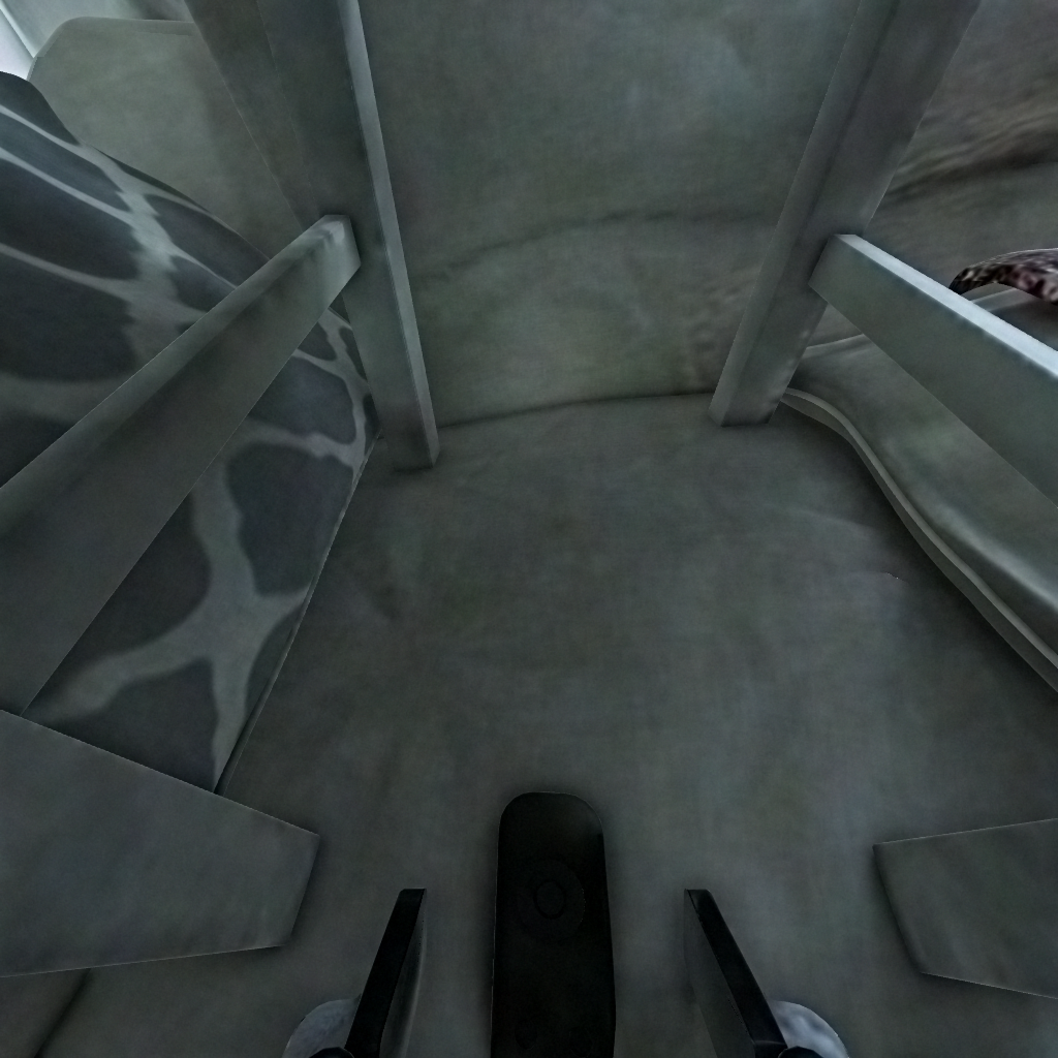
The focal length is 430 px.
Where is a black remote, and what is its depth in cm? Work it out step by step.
Location: (559, 832)
Opposite edges: (495, 924), (611, 926)
Apparent span = √((611 - 495)² + (926 - 924)²) = 116 px
Actual span ≈ 3.5 cm
Distance = focal length × actual span / apparent span = 430 × 3.5 / 116 = 13.0 cm
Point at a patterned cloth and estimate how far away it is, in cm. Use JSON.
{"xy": [1026, 274], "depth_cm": 19.3}
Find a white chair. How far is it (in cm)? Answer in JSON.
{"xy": [169, 884], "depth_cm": 9.4}
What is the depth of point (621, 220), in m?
0.287
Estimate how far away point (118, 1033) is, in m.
0.124
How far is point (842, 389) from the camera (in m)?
0.235
